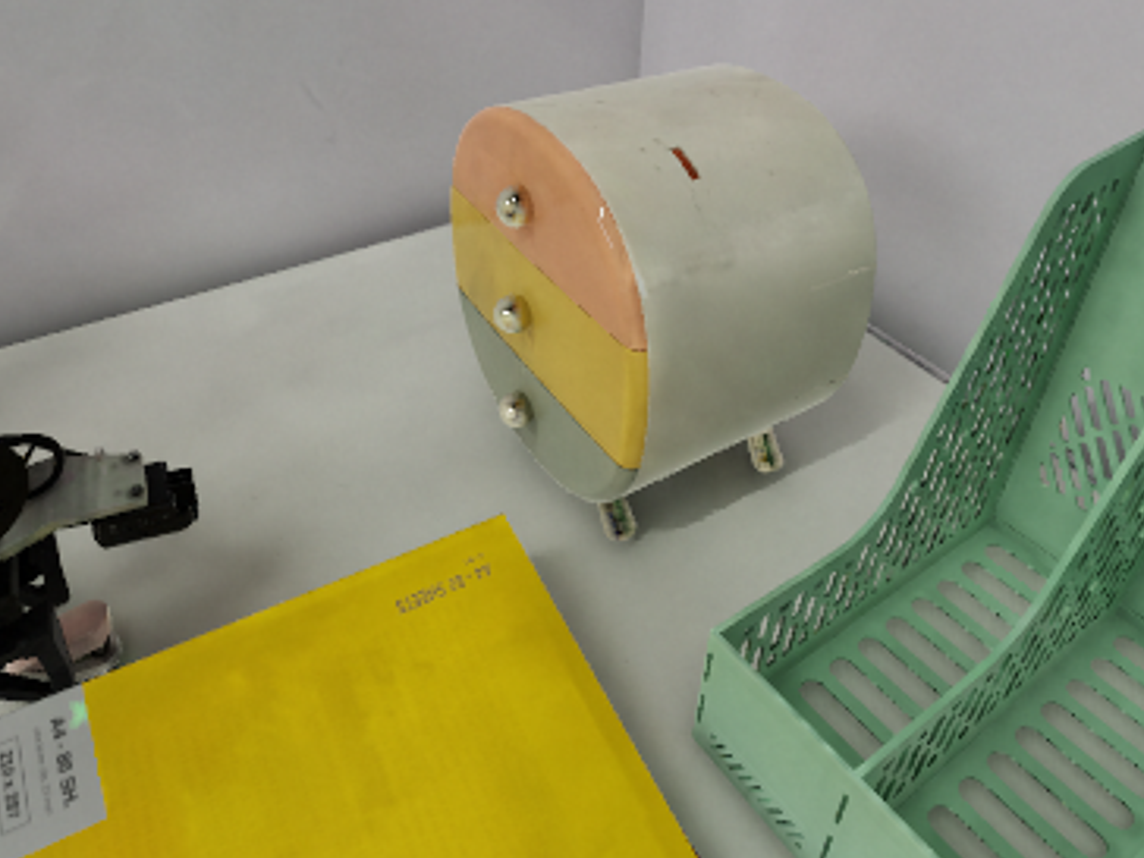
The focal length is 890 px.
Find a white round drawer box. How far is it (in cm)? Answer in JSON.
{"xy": [658, 262], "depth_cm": 44.1}
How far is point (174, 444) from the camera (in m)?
0.646
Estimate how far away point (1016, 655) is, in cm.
42.1
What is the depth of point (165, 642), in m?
0.512
